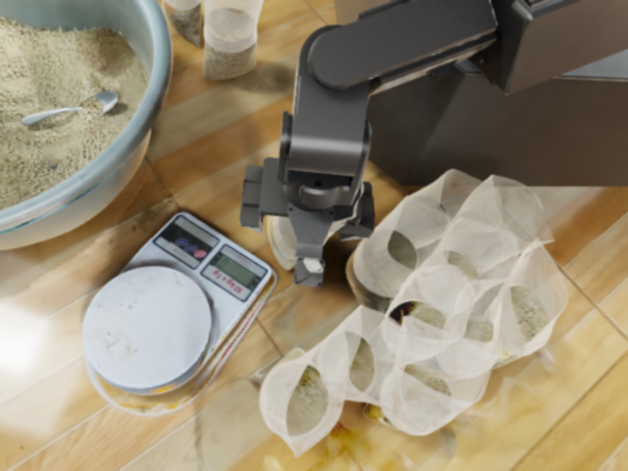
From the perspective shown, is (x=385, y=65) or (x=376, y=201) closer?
(x=385, y=65)

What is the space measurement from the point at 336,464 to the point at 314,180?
32.1 cm

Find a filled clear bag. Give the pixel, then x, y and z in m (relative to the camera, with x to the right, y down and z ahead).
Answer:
(227, 56), at (-0.124, -0.255, 0.660)

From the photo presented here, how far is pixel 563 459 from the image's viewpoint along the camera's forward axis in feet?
1.799

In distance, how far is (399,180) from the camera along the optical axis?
2.058 feet

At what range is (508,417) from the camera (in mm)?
561

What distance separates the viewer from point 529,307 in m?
0.518

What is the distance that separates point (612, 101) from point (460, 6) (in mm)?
258

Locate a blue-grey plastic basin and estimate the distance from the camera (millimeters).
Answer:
(63, 204), 432 millimeters

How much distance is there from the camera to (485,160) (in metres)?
0.590

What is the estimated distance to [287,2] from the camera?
82.1 cm

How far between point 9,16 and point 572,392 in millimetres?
903

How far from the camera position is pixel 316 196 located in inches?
16.37

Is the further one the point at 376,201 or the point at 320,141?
the point at 376,201

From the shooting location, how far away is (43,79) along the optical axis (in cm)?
65.7

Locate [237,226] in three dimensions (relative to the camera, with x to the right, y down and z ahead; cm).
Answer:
(-10.2, -1.3, 62.4)

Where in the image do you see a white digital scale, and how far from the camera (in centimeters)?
[156, 304], 52.4 centimeters

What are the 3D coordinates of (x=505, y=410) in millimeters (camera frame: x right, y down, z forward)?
(234, 213, 564)

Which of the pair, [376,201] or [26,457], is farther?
[376,201]

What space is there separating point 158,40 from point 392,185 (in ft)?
1.194
